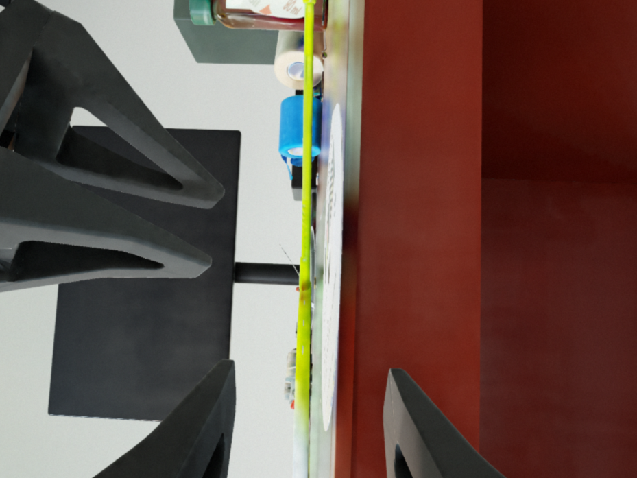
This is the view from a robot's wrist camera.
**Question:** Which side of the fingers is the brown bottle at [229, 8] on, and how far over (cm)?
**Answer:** Left by 8.3 cm.

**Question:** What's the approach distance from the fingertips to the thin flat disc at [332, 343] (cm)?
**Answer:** ~3.5 cm.

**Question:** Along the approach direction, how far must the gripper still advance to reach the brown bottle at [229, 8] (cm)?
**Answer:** ~42.1 cm.

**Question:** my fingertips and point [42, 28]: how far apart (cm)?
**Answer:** ~12.4 cm.

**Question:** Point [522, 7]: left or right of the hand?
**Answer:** Right.

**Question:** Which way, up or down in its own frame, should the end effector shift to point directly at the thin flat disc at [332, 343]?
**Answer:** Down.

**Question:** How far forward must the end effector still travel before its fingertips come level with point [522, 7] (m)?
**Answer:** ~0.292 m.

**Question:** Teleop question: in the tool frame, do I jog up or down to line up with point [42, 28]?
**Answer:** Up.

